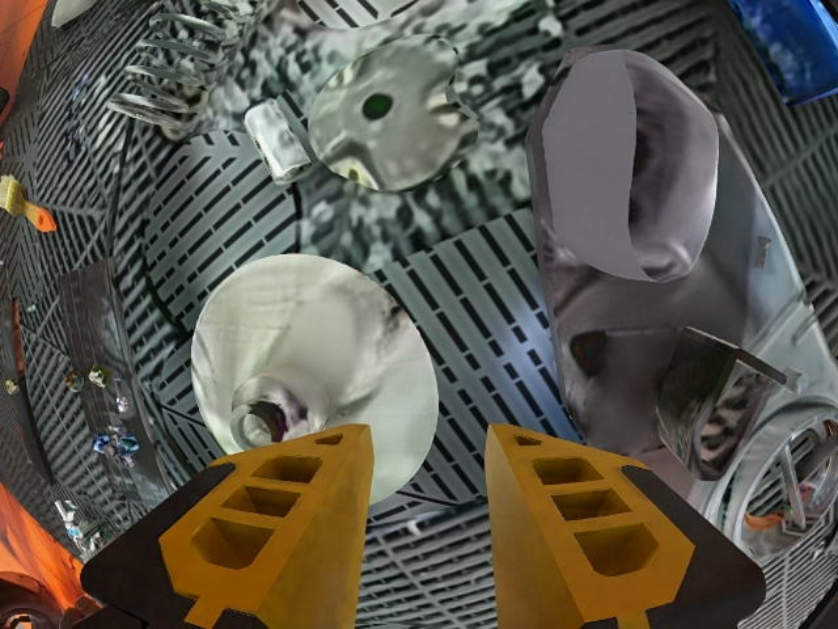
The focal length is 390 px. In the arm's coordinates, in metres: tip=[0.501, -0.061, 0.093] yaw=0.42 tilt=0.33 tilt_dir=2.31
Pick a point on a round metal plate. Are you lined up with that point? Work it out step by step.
Round metal plate: pixel (368, 109)
Spot straight below the gripper: (457, 333)
Gap right in the picture ~ -0.043 m
Gap up in the picture ~ 0.121 m
Picture right, in the arm's axes = (cos(yaw), sin(yaw)) = (cos(0.42), sin(0.42)) = (0.913, 0.408)
Picture up, in the arm's axes = (-sin(yaw), cos(yaw)) = (-0.408, 0.913)
Move = gap right * picture right + gap up * picture up = -0.043 * (0.913, 0.408) + 0.121 * (-0.408, 0.913) = (-0.089, 0.093) m
Goal = tip + move = (0.501, -0.061) + (-0.089, 0.093) = (0.412, 0.032) m
Length of the move = sqrt((-0.089)**2 + 0.093**2) = 0.129 m
Lined up (within 0.02 m)? 0.129 >= 0.02, so no
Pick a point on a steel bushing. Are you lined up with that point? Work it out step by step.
Steel bushing: pixel (284, 142)
Spot straight below the gripper: (457, 333)
Gap right in the picture ~ -0.092 m
Gap up in the picture ~ 0.109 m
Picture right, in the arm's axes = (cos(yaw), sin(yaw)) = (cos(0.42), sin(0.42)) = (0.913, 0.408)
Picture up, in the arm's axes = (-sin(yaw), cos(yaw)) = (-0.408, 0.913)
Move = gap right * picture right + gap up * picture up = -0.092 * (0.913, 0.408) + 0.109 * (-0.408, 0.913) = (-0.128, 0.062) m
Goal = tip + move = (0.501, -0.061) + (-0.128, 0.062) = (0.373, 0.001) m
Length of the move = sqrt((-0.128)**2 + 0.062**2) = 0.142 m
Lined up (within 0.02 m)? 0.142 >= 0.02, so no
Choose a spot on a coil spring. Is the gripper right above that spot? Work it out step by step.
Coil spring: pixel (122, 102)
Spot straight below the gripper: (457, 333)
Gap right in the picture ~ -0.223 m
Gap up in the picture ~ 0.163 m
Picture right, in the arm's axes = (cos(yaw), sin(yaw)) = (cos(0.42), sin(0.42)) = (0.913, 0.408)
Picture up, in the arm's axes = (-sin(yaw), cos(yaw)) = (-0.408, 0.913)
Move = gap right * picture right + gap up * picture up = -0.223 * (0.913, 0.408) + 0.163 * (-0.408, 0.913) = (-0.270, 0.058) m
Goal = tip + move = (0.501, -0.061) + (-0.270, 0.058) = (0.231, -0.003) m
Length of the move = sqrt((-0.270)**2 + 0.058**2) = 0.276 m
Lined up (within 0.02 m)? 0.276 >= 0.02, so no
